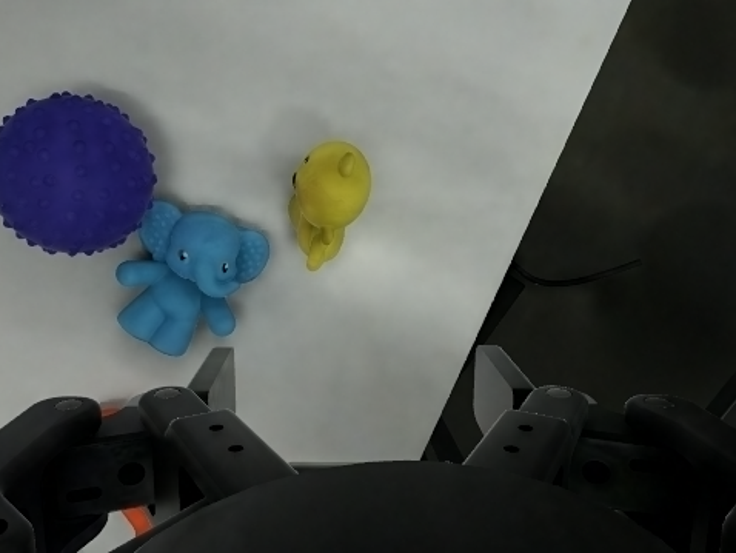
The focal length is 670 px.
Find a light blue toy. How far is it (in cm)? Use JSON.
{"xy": [176, 291], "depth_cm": 38.5}
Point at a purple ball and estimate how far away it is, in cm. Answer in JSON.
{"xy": [59, 188], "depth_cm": 31.5}
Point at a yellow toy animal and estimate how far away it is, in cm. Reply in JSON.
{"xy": [327, 179], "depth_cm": 33.0}
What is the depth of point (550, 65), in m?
0.398
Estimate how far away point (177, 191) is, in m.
0.401
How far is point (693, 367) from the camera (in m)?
1.130
